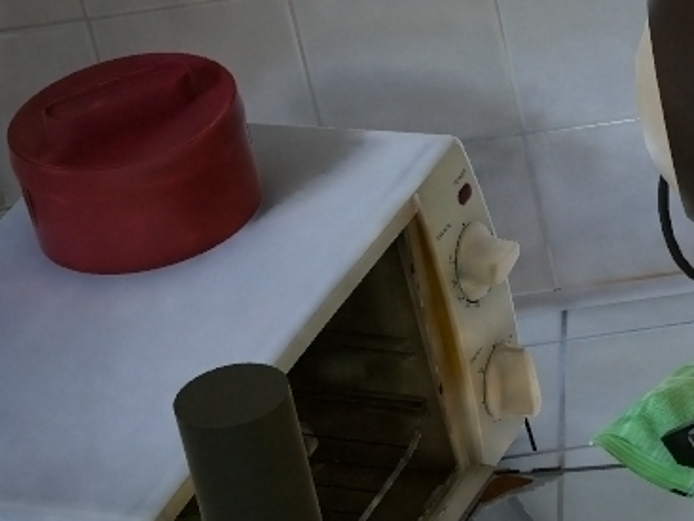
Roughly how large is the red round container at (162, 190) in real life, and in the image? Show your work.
Physical size ~ 11.8 cm
Edge pixels: (24, 201), (248, 126)
Apparent size = sqrt((248 - 24)**2 + (201 - 126)**2) = 236 px
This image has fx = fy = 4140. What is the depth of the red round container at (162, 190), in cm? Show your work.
Distance = focal length * physical size / apparent size = 4140 * 11.8 / 236 = 207.0 cm
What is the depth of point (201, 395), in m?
0.999
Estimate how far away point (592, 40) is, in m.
2.272
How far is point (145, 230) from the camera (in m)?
2.051
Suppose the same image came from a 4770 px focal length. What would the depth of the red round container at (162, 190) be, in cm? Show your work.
Distance = focal length * physical size / apparent size = 4770 * 11.8 / 236 = 238.5 cm
